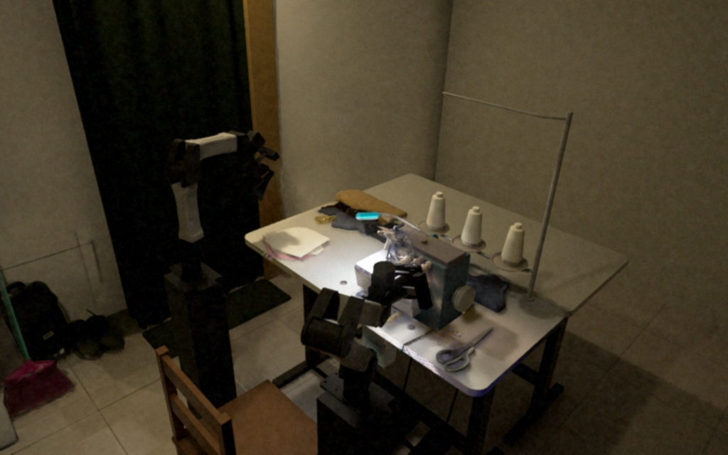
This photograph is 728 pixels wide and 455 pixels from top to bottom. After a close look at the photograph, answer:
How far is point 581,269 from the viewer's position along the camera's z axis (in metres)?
1.845

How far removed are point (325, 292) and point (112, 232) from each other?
1777mm

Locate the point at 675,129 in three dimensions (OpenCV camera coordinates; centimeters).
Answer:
(159.5, -50.5, 262.8)

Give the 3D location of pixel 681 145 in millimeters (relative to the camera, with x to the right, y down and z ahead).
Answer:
(1630, -422, 2630)

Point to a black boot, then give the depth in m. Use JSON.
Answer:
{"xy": [94, 323], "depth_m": 2.490}

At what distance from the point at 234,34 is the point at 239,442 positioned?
177.9 centimetres

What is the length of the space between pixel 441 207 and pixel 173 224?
4.555 feet

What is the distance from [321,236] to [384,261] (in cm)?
70.8

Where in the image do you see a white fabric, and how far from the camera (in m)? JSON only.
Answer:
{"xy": [296, 236], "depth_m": 1.961}

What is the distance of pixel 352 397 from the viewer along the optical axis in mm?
1248

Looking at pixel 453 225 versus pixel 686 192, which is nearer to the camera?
pixel 453 225

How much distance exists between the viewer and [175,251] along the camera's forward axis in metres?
2.552

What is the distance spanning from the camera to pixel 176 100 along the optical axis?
2280mm

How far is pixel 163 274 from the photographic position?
2.581 m

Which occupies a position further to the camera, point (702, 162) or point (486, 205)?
point (702, 162)

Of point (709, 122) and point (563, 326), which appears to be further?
point (709, 122)

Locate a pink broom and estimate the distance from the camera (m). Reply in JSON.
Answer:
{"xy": [30, 394], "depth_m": 2.120}

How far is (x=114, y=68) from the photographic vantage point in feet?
6.737

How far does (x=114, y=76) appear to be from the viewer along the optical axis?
206.4 centimetres

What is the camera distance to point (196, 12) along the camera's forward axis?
2.197 m
